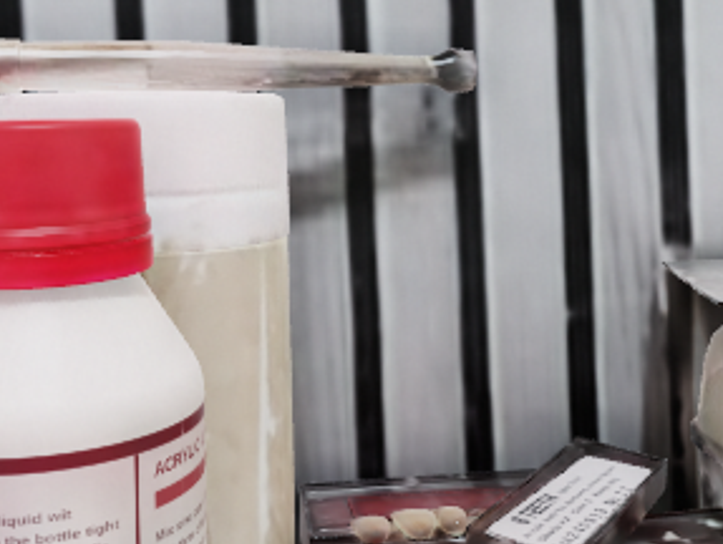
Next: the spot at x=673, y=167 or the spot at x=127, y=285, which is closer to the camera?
the spot at x=127, y=285
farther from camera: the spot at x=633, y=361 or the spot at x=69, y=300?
the spot at x=633, y=361
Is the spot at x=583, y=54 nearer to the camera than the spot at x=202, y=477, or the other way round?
the spot at x=202, y=477
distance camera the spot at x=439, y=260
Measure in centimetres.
23.8 cm
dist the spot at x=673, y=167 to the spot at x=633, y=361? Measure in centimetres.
5.0 cm
